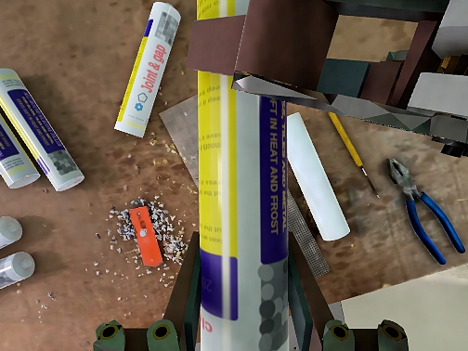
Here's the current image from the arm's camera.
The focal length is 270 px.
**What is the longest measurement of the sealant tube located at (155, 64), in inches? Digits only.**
8.6

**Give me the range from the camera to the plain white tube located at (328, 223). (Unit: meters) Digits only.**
0.445

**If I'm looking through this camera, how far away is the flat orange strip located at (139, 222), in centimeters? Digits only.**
48.3

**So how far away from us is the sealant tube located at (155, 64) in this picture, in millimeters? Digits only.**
443

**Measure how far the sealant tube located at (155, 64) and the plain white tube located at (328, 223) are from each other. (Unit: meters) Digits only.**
0.383

